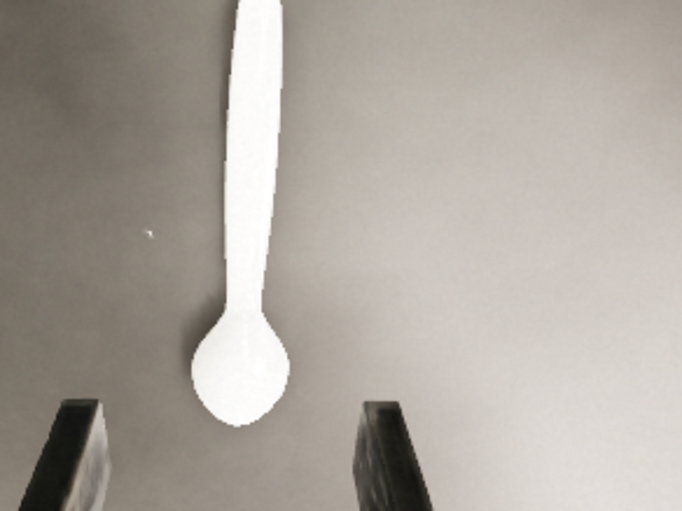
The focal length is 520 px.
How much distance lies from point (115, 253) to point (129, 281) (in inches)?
0.42

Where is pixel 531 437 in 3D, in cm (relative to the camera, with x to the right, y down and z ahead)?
(6.6, 6.4, 21.8)

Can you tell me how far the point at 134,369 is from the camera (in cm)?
17.2

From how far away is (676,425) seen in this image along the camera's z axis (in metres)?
0.223

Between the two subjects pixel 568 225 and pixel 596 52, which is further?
pixel 568 225

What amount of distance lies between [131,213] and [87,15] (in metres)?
0.054

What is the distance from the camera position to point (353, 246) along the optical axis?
15.6cm

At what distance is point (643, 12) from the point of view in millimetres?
130

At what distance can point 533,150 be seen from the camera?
0.481 ft

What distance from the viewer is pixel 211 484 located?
0.212 m

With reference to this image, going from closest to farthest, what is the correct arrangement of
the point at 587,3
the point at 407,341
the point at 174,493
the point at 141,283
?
the point at 587,3, the point at 141,283, the point at 407,341, the point at 174,493

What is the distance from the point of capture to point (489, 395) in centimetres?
20.1

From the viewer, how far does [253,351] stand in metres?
0.159

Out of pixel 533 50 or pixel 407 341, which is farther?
pixel 407 341

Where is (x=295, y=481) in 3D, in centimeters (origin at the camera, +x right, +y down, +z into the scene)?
(-2.0, 8.7, 21.7)

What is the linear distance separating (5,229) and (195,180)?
5.7cm
